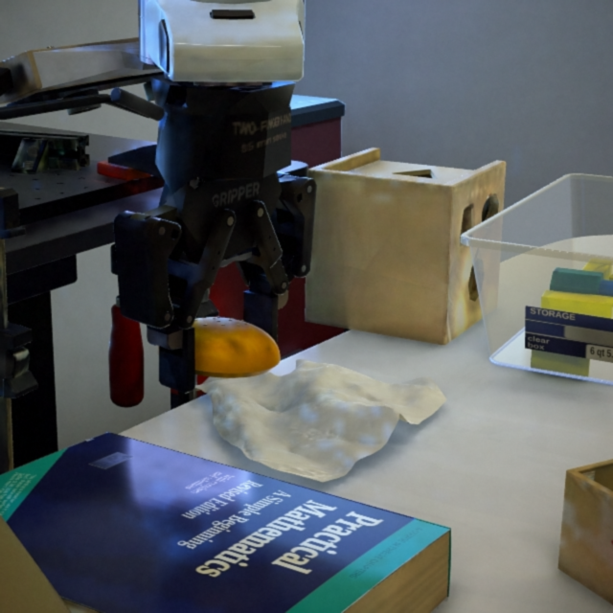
[request] What's the z-distance of the white wipe at <287, 433> from the camera?
[reply] 89.9 cm.
[request] What depth would a depth sensor at the camera report for the orange disc at <257, 352>?
[reply] 70.4 cm.
[request] From the camera's viewpoint, is the point at <21, 5> closer in than the point at <173, 373>?
[reply] No.
[request] what is distance of the point at <593, 477> to the camera
[reply] 70.9 cm.
[request] which is nearer, the point at <384, 410> or the point at <108, 395>
[reply] The point at <384, 410>.
[request] Along the camera's viewing axis, how much farther is the point at <446, 273> than the point at <238, 54>?
[reply] 51.3 cm.
